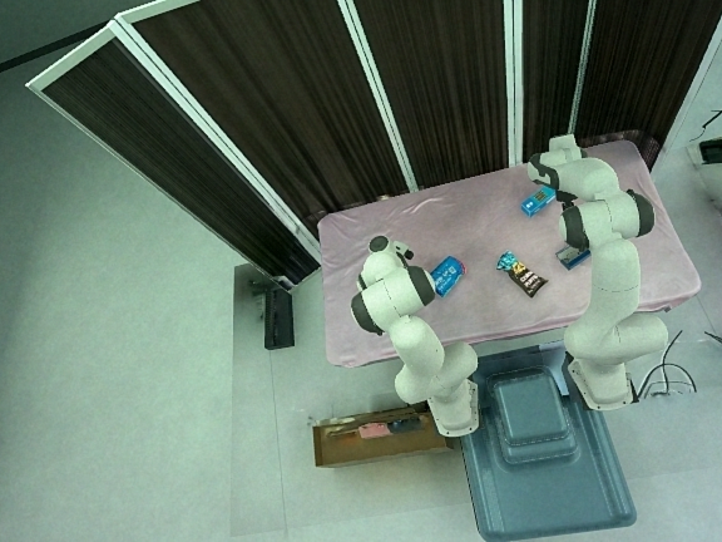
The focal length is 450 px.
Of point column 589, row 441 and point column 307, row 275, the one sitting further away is point column 307, row 275.
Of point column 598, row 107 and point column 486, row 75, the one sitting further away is point column 598, row 107.
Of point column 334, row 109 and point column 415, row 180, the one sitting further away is point column 415, row 180.
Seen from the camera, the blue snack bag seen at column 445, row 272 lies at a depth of 176 cm.
